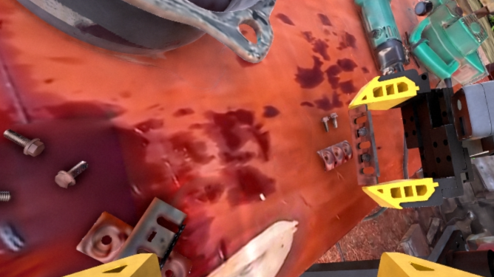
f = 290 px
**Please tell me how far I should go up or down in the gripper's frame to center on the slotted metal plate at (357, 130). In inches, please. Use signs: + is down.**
1.6

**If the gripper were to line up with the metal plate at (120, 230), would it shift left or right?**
left

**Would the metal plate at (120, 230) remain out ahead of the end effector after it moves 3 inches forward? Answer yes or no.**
Yes

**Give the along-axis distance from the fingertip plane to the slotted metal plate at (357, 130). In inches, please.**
8.7

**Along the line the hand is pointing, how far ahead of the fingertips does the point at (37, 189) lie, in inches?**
3.8

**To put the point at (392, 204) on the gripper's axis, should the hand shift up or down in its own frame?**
down

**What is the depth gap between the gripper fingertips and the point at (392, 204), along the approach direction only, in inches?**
6.7

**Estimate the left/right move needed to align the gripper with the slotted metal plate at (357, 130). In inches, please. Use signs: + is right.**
3.6

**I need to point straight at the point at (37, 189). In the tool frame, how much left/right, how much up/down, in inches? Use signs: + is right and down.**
-6.0, 1.3

